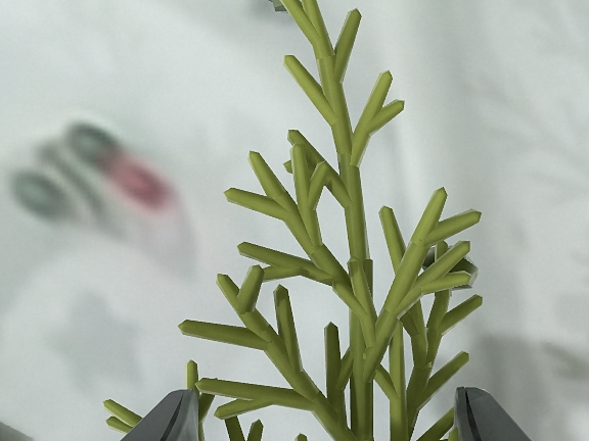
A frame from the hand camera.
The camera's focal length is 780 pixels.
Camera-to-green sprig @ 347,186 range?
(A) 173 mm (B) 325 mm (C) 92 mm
C
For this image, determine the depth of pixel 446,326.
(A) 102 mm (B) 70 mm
A
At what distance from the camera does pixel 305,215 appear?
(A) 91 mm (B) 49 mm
A
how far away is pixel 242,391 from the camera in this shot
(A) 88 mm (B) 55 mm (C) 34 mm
A
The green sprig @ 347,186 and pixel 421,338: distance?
23 mm
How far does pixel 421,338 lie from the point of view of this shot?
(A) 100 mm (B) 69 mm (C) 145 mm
A
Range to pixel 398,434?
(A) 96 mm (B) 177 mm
A
